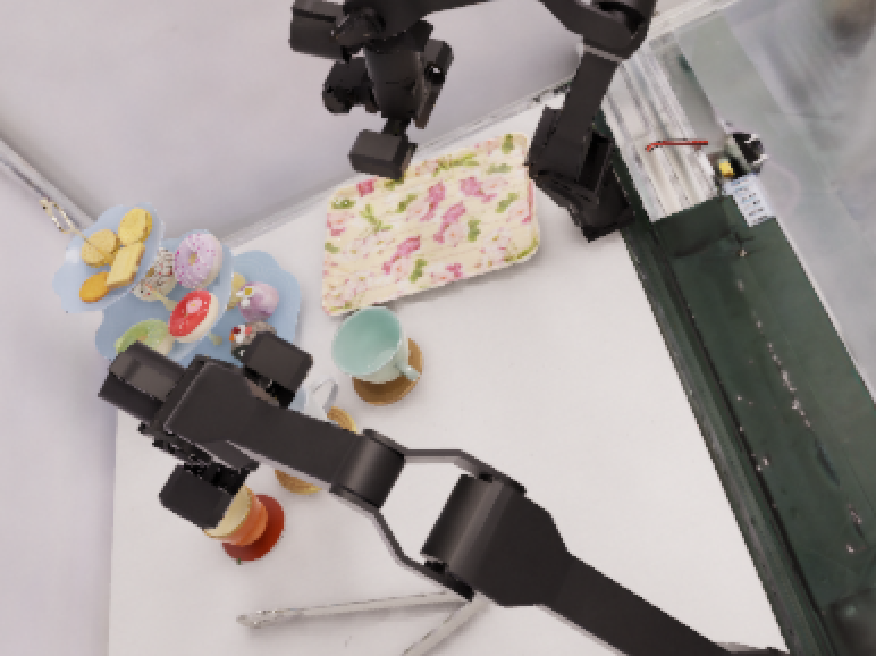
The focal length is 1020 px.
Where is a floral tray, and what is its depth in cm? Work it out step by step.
Pixel: (457, 214)
Edge pixels: (324, 252), (535, 191)
Size in pixels = √((535 − 324)² + (252 − 191)²) = 220 px
True size ≈ 29.6 cm
Distance = focal length × true size ÷ size in pixels = 1020 × 29.6 ÷ 220 = 137.2 cm
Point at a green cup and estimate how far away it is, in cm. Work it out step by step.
Pixel: (377, 343)
Edge pixels: (356, 311), (381, 383)
Size in pixels = √((381 − 356)² + (383 − 311)²) = 76 px
True size ≈ 9.2 cm
Distance = focal length × true size ÷ size in pixels = 1020 × 9.2 ÷ 76 = 123.5 cm
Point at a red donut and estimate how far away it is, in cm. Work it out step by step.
Pixel: (180, 325)
Edge pixels: (178, 340), (209, 292)
Size in pixels = √((209 − 178)² + (340 − 292)²) = 57 px
True size ≈ 6.6 cm
Distance = focal length × true size ÷ size in pixels = 1020 × 6.6 ÷ 57 = 118.1 cm
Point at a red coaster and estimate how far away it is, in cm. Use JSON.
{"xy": [264, 543], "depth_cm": 113.8}
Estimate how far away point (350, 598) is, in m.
1.062
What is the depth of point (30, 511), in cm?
114.7
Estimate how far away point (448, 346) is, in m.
1.202
